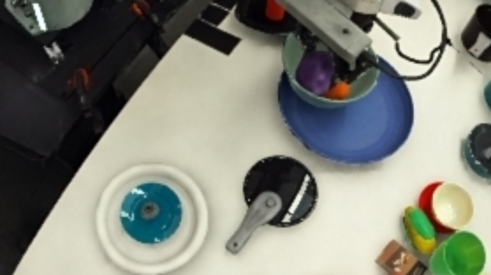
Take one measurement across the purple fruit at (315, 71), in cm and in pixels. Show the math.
Actual size ≈ 7.1 cm
Edges: (315, 51), (315, 95)
Size in the image = 95 − 51 = 44 px
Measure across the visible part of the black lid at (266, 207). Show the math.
Actual size ≈ 10.1 cm
Edges: (249, 171), (276, 227)
Size in the image = √((276 − 249)² + (227 − 171)²) = 62 px
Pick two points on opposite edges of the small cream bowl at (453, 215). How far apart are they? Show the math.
Actual size ≈ 7.8 cm
Edges: (452, 183), (452, 229)
Size in the image = 229 − 183 = 46 px
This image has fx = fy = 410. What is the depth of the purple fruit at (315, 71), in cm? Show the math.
Distance from the camera = focal length × actual size / size in the image = 410 × 7.1 / 44 = 66.2 cm
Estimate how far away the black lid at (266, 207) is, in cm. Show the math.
Distance from the camera = focal length × actual size / size in the image = 410 × 10.1 / 62 = 66.8 cm
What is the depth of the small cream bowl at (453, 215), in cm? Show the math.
Distance from the camera = focal length × actual size / size in the image = 410 × 7.8 / 46 = 69.5 cm
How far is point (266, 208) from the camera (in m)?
0.632
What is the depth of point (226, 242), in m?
0.619
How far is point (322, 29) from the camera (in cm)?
47.3
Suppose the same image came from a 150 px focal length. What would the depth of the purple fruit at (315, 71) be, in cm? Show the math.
Distance from the camera = focal length × actual size / size in the image = 150 × 7.1 / 44 = 24.2 cm
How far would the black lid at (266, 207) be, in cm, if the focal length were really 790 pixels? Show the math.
Distance from the camera = focal length × actual size / size in the image = 790 × 10.1 / 62 = 128.7 cm
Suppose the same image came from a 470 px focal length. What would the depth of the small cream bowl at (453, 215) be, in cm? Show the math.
Distance from the camera = focal length × actual size / size in the image = 470 × 7.8 / 46 = 79.7 cm
